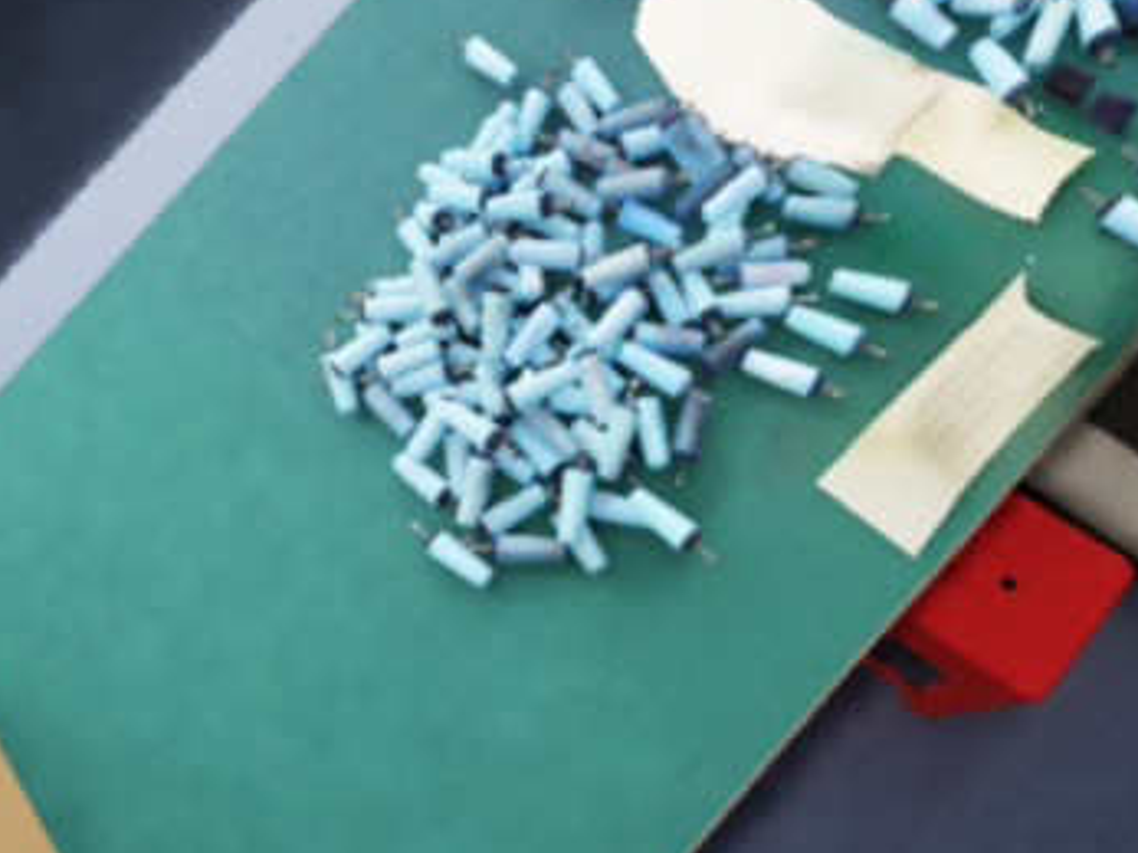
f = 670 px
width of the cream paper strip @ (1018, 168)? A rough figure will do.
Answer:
13 cm.
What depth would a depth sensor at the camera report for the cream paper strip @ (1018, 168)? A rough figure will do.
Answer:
85 cm.
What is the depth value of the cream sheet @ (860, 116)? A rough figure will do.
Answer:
90 cm.
